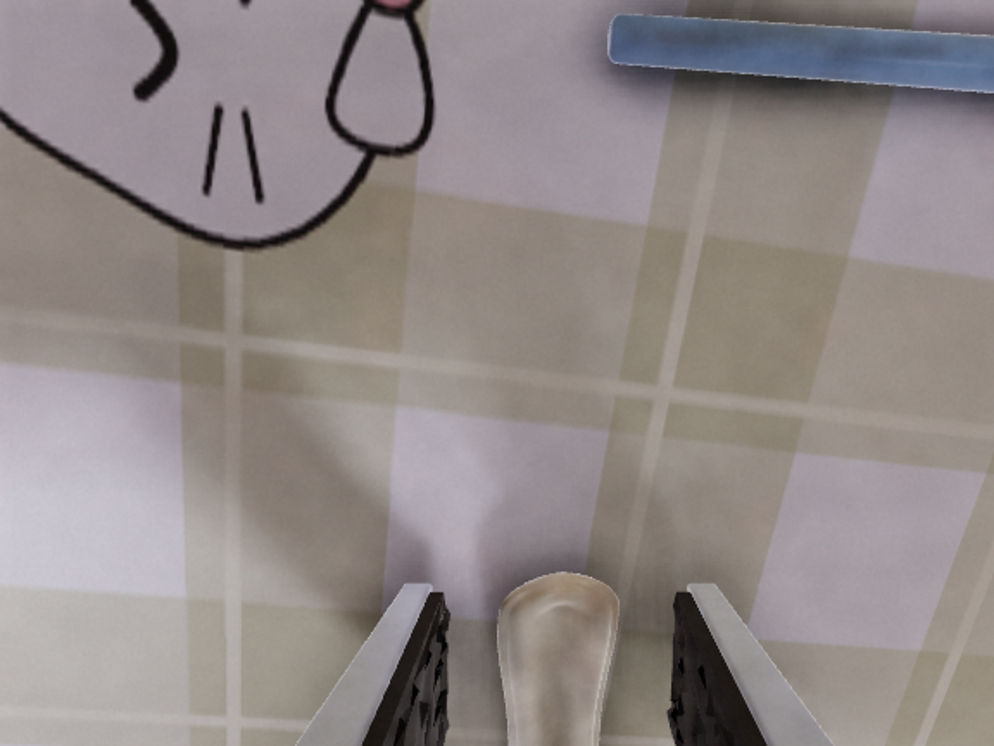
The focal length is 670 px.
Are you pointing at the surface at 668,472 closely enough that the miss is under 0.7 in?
No.
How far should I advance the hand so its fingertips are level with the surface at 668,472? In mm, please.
8 mm.
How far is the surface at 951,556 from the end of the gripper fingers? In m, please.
0.070 m.
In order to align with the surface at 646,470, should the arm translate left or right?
Right.
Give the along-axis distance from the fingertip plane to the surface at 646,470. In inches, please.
0.3 in.
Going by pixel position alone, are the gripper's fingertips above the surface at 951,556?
No.
